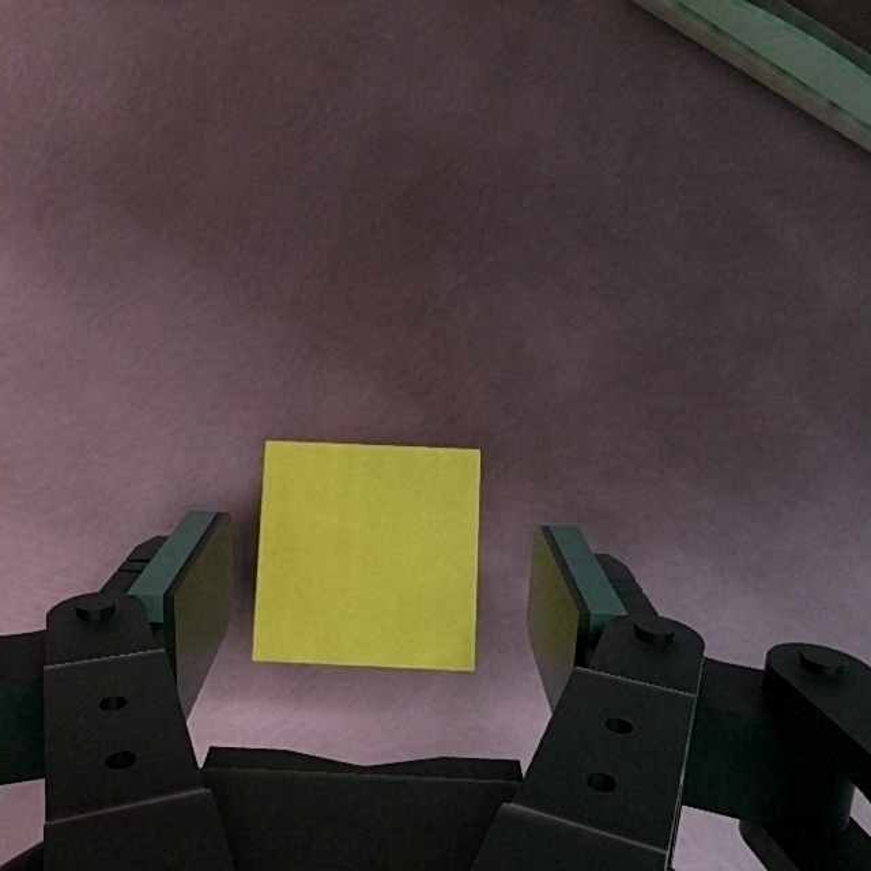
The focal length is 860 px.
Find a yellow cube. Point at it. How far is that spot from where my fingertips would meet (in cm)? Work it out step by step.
Where the fingertips would meet: at (379, 575), depth ≈ 15.1 cm
Yellow cube: at (410, 584), depth ≈ 13.7 cm
Ahead = object depth - fingertip depth = 13.7 - 15.1 = -1.4 cm
Right of the fingertips ≈ 0.5 cm
Down from the fingertips ≈ -0.1 cm
Total distance = sqrt(ahead^2 + right^2 + down^2) = sqrt((-1.4)^2 + 0.5^2 + (-0.1)^2) = 1.5 cm
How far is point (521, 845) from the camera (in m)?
0.06
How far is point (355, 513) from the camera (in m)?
0.14
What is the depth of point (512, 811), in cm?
6.4
